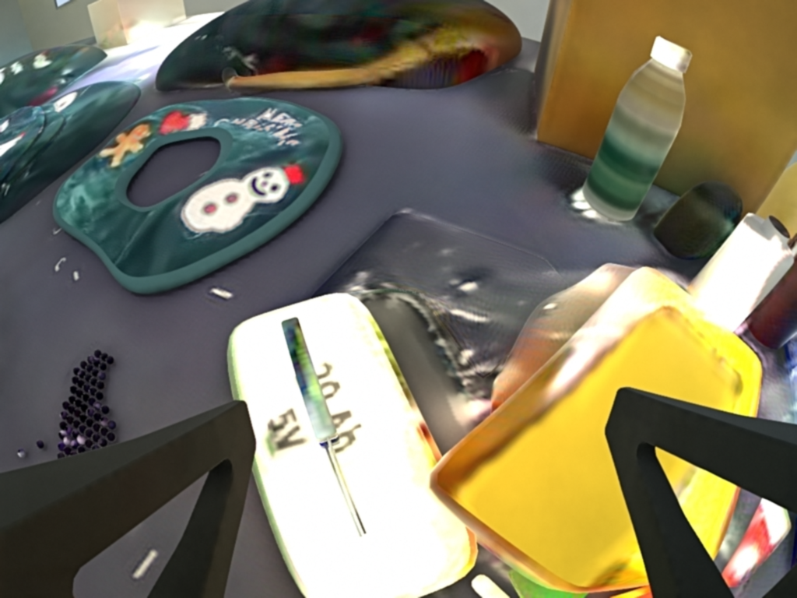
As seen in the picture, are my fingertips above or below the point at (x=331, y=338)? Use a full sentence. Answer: The fingertips appear below the point at (x=331, y=338) in the picture.
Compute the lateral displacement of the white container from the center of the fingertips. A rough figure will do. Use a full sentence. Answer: The lateral shift required before the jaws line up with the white container is 23 cm to the right.
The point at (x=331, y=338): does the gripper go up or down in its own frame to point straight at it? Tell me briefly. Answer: It's down in the gripper's frame.
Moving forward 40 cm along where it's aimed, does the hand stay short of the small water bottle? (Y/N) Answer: N
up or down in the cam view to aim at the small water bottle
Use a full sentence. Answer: To point straight at the small water bottle, the robot's hand shifts in its camera picture up.
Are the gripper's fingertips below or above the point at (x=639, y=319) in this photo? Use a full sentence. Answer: The gripper's fingertips appear below the point at (x=639, y=319) in the photo.
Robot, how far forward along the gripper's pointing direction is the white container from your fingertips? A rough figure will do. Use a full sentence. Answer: Along the gripper's pointing direction, the white container lies ahead of the fingertips by 11 cm.
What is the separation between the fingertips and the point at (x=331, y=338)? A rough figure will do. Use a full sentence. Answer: From the end effector fingertips to the point at (x=331, y=338) it is 11 cm.
